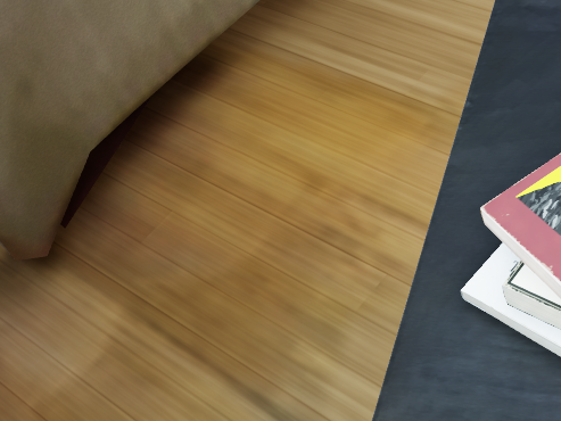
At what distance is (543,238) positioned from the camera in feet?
1.431

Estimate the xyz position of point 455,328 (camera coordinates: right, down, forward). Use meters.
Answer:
(0.084, 0.056, 0.473)

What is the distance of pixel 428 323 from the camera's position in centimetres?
48.0

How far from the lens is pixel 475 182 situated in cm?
52.7

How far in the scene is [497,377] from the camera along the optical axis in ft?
1.474

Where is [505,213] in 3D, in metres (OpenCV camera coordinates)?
(0.103, 0.001, 0.452)

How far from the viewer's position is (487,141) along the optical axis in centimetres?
54.2

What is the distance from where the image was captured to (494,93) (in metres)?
0.563

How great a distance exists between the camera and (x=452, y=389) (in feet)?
1.486

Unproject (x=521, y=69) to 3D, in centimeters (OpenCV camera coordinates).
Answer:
(13.8, -8.0, 56.8)

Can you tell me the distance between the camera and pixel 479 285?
0.473 metres

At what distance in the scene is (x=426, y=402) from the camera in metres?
0.453
